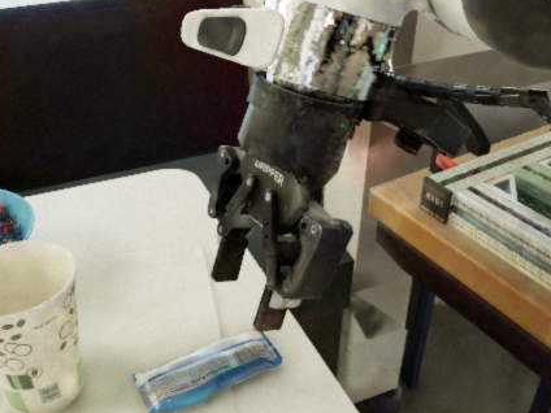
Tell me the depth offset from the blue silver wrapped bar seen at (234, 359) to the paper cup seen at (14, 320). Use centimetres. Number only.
-10.1

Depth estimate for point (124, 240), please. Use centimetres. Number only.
65.3

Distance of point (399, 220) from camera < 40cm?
Nope.

